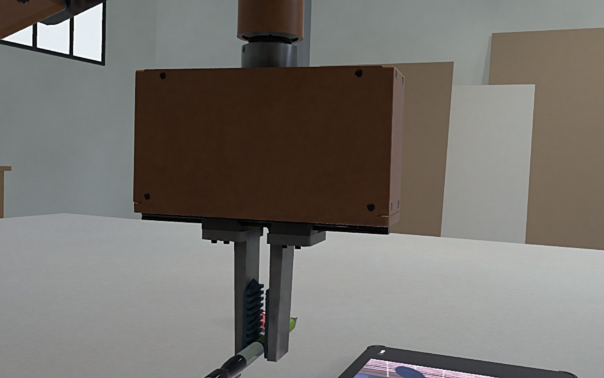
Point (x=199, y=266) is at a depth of 0.992 meters.
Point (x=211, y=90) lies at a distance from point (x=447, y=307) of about 0.498 meters.
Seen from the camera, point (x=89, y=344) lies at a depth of 0.571 meters.
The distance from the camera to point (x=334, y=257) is 1.128 meters.
